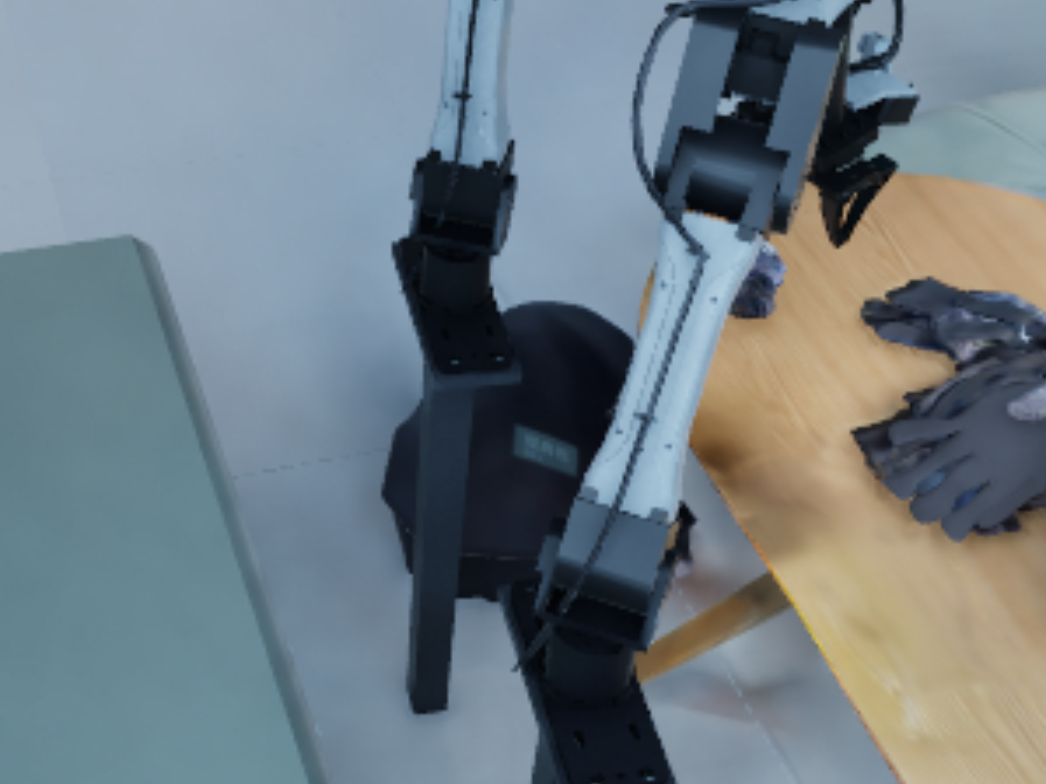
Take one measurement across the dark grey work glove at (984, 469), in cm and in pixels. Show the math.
True size ≈ 9.7 cm
Edge pixels: (964, 409), (1001, 520)
Size in the image = sqrt((1001 - 964)^2 + (520 - 409)^2) = 117 px
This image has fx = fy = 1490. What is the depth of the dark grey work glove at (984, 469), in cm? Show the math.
Depth = focal length * true size / size in the image = 1490 * 9.7 / 117 = 123.5 cm
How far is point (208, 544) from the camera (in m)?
1.40
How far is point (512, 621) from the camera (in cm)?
112.1
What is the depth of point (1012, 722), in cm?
108.3
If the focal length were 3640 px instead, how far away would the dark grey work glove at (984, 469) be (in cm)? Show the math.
Depth = focal length * true size / size in the image = 3640 * 9.7 / 117 = 301.8 cm
